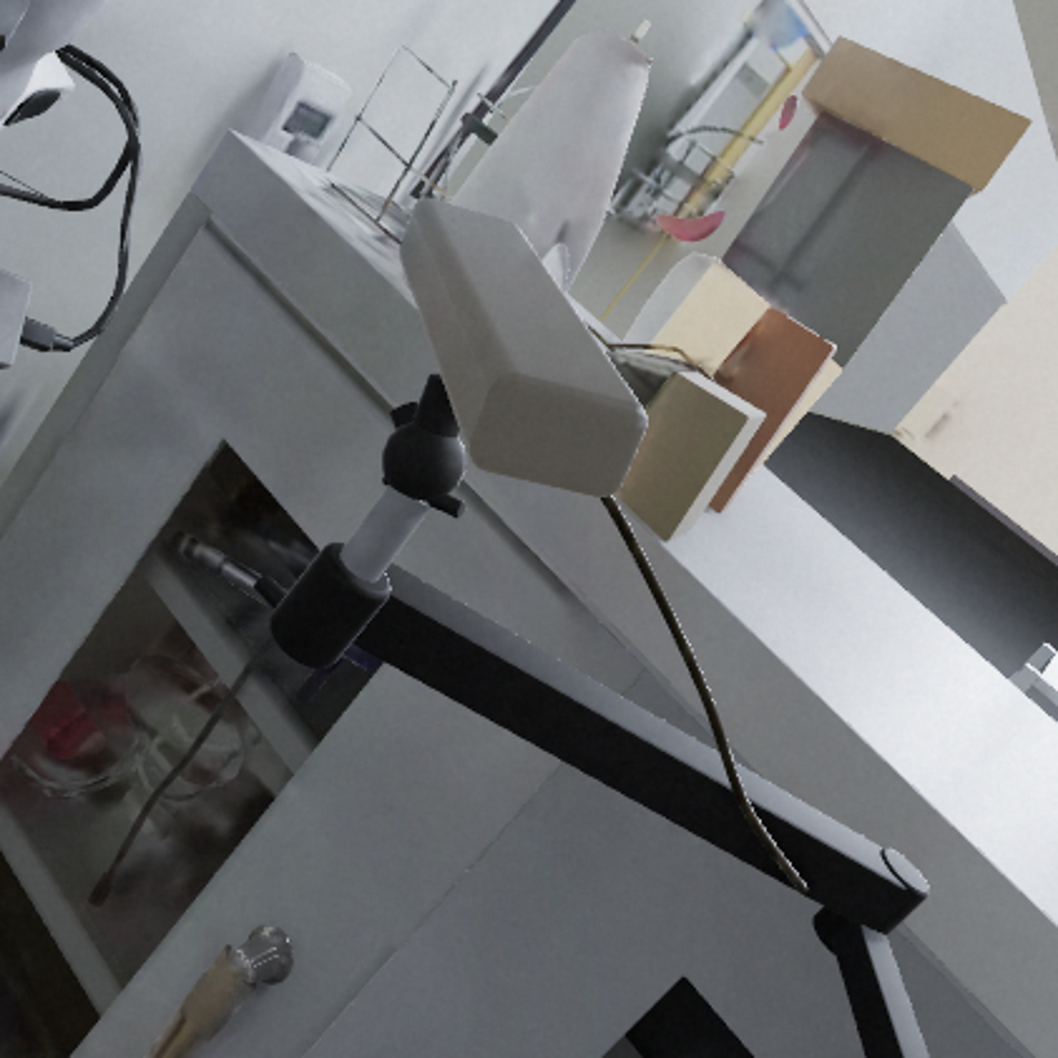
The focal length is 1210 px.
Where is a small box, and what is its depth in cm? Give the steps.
Pixel: (689, 418)
Edges: (637, 514), (721, 387)
Apparent size = sqrt((721 - 637)^2 + (514 - 387)^2) = 152 px
Physical size ≈ 8.8 cm
Distance from the camera = focal length * physical size / apparent size = 1210 * 8.8 / 152 = 70.1 cm
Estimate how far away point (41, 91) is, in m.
0.510
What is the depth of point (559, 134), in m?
0.734
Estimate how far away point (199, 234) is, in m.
0.830
